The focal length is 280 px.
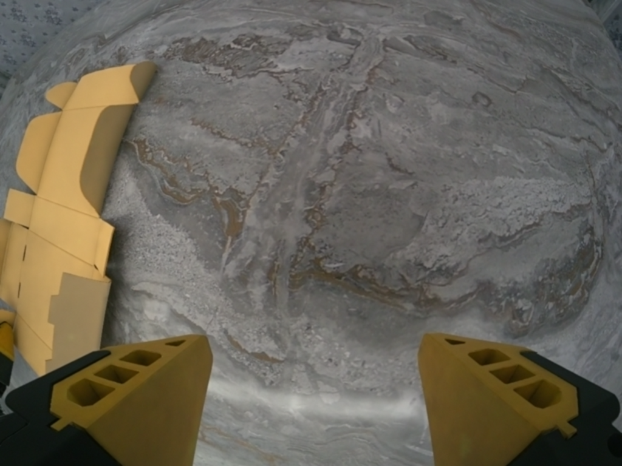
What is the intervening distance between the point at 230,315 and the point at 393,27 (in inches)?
8.96

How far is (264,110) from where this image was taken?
166 mm

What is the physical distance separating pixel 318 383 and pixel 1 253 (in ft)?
1.268

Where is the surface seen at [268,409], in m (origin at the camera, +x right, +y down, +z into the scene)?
(-0.027, 0.110, 0.147)

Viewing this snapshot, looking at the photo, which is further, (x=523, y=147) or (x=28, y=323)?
(x=28, y=323)

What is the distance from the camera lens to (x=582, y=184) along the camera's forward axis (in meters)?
0.126

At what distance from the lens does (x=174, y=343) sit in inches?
3.07

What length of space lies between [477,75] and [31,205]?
0.439m

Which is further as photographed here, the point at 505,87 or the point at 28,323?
the point at 28,323

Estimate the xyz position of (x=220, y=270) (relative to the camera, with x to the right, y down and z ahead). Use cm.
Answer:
(-5.4, 2.3, 16.0)

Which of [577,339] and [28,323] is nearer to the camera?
[577,339]

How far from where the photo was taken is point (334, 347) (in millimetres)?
145

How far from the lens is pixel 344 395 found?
0.142 meters

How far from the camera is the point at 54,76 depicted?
23.5cm

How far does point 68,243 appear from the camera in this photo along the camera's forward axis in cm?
18.5

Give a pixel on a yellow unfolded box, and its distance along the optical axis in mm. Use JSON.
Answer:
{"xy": [53, 151], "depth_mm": 202}

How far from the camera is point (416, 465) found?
12.8cm

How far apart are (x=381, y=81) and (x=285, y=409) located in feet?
0.699
